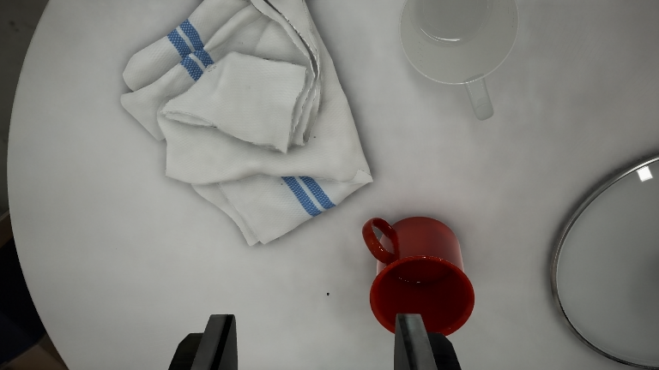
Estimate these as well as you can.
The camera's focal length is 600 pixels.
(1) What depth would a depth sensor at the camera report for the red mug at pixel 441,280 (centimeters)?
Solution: 59.5 cm.
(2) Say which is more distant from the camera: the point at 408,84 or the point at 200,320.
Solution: The point at 200,320.
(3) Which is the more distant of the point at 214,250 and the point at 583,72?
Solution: The point at 214,250.
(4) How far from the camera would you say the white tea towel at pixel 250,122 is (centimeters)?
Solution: 51.4 cm.
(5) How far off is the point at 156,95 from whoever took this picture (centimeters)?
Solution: 53.2 cm.
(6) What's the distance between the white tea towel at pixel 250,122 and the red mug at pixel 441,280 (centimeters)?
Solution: 24.7 cm.
